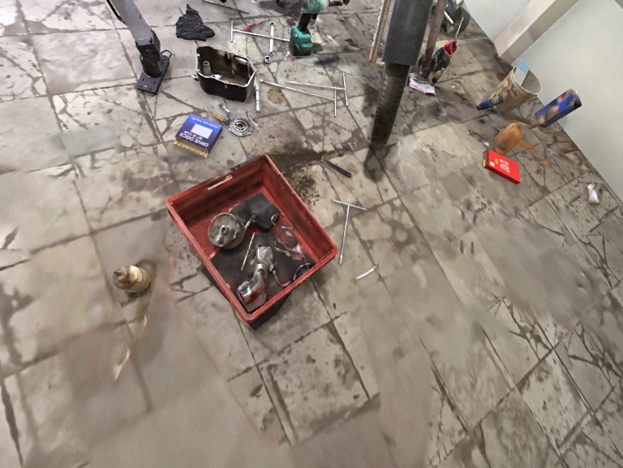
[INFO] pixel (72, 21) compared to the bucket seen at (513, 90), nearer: pixel (72, 21)
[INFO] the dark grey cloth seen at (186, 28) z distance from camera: 1154 millimetres
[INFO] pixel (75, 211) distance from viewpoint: 824 millimetres
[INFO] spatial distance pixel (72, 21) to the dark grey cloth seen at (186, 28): 425 millimetres
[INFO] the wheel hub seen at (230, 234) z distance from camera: 837 millimetres
